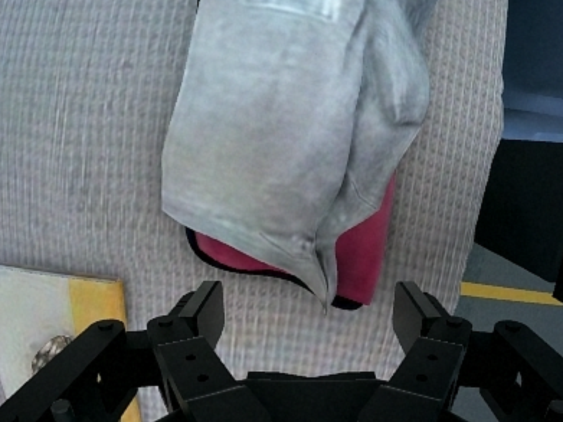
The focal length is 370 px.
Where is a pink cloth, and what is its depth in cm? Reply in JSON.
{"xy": [366, 235], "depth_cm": 24.4}
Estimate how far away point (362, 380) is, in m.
0.08
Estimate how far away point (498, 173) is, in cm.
41.3
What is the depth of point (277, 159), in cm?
19.2
